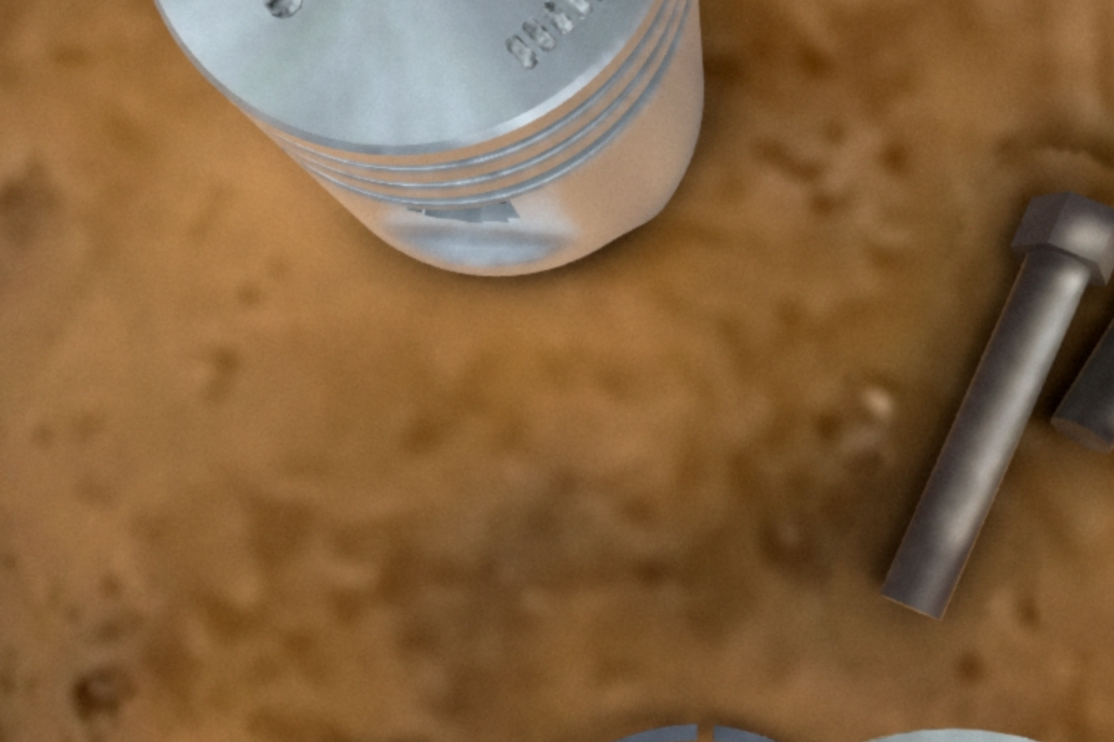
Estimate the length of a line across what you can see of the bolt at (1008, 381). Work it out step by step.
Actual size ≈ 5.5 cm
Edge pixels: (909, 609), (1088, 197)
Size in the image = √((1088 - 909)² + (609 - 197)²) = 449 px
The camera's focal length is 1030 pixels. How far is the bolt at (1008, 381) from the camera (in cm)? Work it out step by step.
Distance from the camera = focal length · actual size / size in the image = 1030 · 5.5 / 449 = 12.6 cm
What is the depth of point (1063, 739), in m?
0.13
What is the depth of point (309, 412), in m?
0.14
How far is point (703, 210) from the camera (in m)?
0.14
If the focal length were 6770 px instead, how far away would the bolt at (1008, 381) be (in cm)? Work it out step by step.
Distance from the camera = focal length · actual size / size in the image = 6770 · 5.5 / 449 = 82.9 cm
